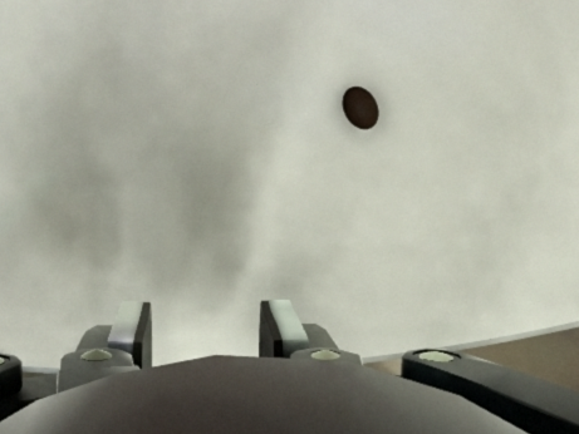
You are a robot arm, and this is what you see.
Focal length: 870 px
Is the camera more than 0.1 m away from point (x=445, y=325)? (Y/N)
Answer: Y
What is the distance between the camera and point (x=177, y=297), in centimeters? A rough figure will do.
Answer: 22 cm
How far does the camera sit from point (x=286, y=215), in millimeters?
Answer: 218 mm
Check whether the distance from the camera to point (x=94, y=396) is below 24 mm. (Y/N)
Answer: N
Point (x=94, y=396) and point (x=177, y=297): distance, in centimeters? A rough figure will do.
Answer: 16 cm
